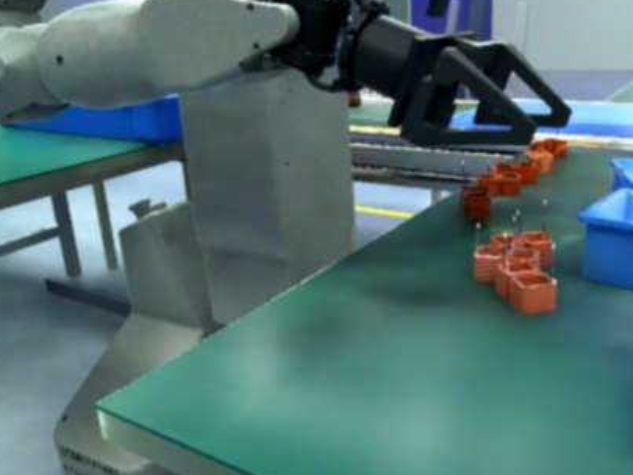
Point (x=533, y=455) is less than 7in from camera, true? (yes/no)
No.
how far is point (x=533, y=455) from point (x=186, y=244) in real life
About 32.6in.
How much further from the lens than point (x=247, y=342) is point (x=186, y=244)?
About 24.1in.
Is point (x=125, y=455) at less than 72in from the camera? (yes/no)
Yes.
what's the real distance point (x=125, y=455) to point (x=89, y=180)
About 17.8in.
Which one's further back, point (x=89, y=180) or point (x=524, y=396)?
Point (x=89, y=180).
